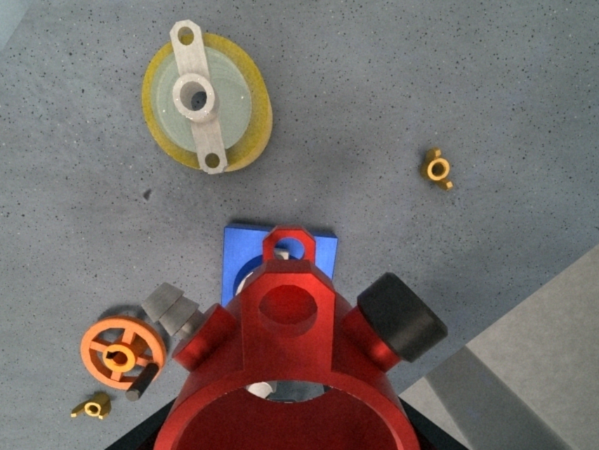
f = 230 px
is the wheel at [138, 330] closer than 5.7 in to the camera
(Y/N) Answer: N.
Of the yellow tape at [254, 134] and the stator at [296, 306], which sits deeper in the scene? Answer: My answer is the yellow tape.
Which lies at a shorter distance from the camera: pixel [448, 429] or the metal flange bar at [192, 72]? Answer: The metal flange bar at [192, 72] is nearer the lens.
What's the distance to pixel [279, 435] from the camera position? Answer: The camera is 3.8 in from pixel [279, 435].
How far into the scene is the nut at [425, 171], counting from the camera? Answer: Approximately 9.5 in.
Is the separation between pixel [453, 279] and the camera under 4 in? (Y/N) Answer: N.
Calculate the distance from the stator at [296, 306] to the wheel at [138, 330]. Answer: Around 10.6 in.
